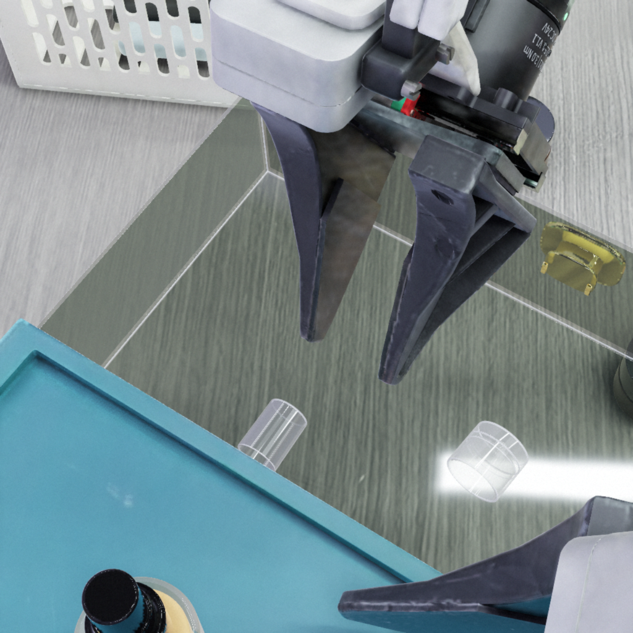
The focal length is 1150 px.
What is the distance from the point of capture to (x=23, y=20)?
66.7cm

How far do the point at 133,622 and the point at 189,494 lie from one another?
0.361ft

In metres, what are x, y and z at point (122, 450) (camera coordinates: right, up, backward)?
(-0.071, -0.049, -0.419)

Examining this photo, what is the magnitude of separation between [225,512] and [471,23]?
0.19 meters

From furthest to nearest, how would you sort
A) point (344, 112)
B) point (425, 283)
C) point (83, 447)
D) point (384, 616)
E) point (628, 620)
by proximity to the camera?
point (83, 447) → point (425, 283) → point (384, 616) → point (344, 112) → point (628, 620)

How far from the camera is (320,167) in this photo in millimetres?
380

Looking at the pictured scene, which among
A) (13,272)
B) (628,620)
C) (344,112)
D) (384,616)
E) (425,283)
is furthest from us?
(13,272)

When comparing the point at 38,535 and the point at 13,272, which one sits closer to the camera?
the point at 38,535

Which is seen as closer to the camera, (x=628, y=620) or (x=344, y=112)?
(x=628, y=620)

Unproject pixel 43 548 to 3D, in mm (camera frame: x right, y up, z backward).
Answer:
(-95, -81, -401)

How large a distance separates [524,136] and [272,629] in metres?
0.18

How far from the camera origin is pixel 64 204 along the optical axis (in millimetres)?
674

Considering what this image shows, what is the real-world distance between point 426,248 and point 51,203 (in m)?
0.36

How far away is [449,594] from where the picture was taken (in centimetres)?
31.4

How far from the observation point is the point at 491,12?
359mm

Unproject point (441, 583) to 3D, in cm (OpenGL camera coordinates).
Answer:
(3.5, -7.4, -31.9)

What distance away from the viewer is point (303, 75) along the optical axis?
0.954 feet

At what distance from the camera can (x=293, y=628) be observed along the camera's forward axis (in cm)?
38.4

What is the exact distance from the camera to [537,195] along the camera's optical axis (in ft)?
2.19

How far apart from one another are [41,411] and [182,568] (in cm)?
8.2

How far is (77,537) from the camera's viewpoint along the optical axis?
1.320 ft

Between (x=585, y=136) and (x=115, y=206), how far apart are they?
11.13 inches

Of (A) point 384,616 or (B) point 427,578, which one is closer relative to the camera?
(A) point 384,616
